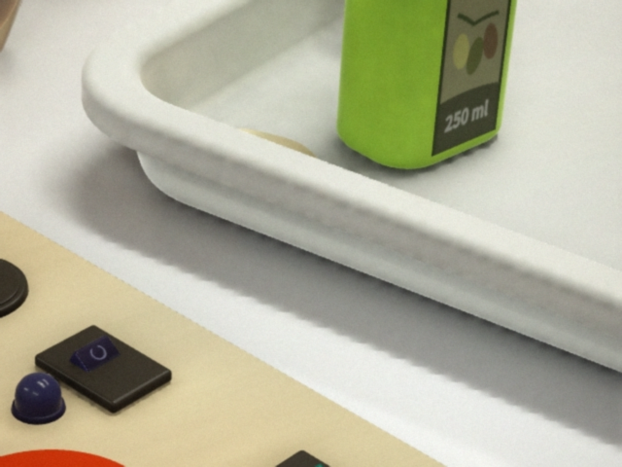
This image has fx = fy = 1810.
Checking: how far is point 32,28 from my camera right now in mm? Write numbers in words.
five hundred twenty-eight millimetres

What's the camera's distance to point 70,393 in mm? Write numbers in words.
three hundred thirty millimetres

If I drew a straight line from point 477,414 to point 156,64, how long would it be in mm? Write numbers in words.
one hundred thirty-two millimetres

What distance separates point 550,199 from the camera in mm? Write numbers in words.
four hundred forty-seven millimetres

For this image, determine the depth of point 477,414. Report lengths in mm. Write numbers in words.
three hundred seventy-nine millimetres

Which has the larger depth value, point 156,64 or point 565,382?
point 156,64

